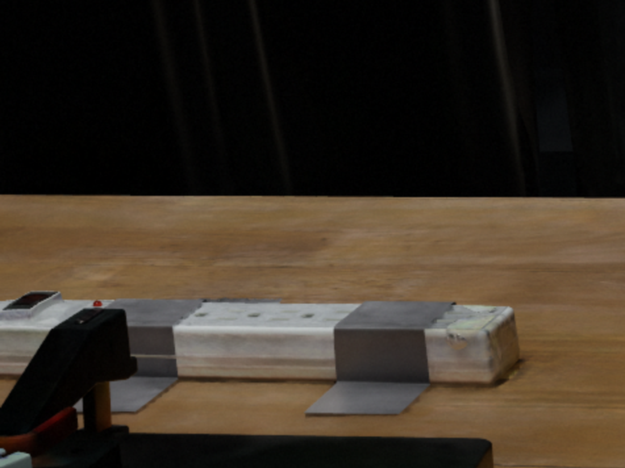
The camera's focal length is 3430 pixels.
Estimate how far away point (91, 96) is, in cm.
212.8
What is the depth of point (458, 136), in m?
2.023
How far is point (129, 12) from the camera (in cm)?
211.0
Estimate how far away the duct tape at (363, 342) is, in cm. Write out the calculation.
True size ≈ 4.9 cm
Edges: (334, 342), (428, 373)
Apparent size = √((428 - 334)² + (373 - 342)²) = 99 px
Depth = focal length · true size / apparent size = 3430 · 4.9 / 99 = 169.8 cm
